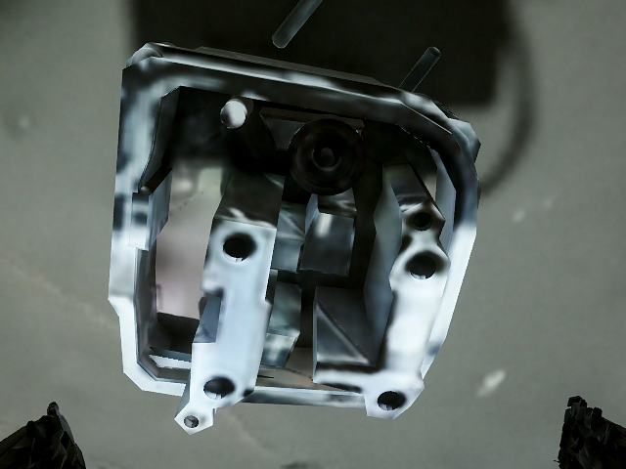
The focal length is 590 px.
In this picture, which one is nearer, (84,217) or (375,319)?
(375,319)

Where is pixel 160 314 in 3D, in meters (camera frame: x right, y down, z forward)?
(-0.061, 0.032, 0.237)

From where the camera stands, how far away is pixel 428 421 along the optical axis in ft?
1.069

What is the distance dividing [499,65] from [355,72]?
62mm

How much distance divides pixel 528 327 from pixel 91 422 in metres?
0.240

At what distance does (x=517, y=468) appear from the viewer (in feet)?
1.109

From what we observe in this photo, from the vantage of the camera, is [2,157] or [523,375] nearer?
[2,157]

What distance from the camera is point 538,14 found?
0.813 feet

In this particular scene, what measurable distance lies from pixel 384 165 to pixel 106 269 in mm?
157

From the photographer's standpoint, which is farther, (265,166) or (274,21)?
(274,21)

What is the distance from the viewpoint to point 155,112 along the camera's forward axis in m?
0.178

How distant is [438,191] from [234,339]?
89 millimetres

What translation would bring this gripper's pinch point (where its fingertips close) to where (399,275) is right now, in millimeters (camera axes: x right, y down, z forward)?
(23, -26, 62)

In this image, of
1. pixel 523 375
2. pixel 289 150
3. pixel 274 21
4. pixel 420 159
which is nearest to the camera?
pixel 289 150

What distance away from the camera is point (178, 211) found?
0.221m

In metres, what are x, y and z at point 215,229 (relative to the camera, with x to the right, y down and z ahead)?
(-0.027, -0.002, 0.166)

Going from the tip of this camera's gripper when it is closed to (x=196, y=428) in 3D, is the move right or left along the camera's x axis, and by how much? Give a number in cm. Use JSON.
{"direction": "left", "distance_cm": 3.9}

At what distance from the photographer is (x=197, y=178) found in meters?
0.216

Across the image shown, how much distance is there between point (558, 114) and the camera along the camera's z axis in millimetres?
263

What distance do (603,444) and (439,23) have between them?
197 mm

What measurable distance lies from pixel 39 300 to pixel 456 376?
21.8 centimetres

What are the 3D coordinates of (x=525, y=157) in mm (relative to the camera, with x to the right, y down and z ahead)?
(97, -35, 271)

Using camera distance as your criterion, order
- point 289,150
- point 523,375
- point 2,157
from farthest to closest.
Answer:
point 523,375, point 2,157, point 289,150

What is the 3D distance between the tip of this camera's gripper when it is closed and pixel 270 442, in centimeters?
23.6

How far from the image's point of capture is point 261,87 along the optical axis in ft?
0.575

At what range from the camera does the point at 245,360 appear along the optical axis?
0.182 metres

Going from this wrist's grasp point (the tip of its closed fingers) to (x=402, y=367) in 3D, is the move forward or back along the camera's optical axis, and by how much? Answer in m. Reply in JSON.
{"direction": "forward", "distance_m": 0.074}
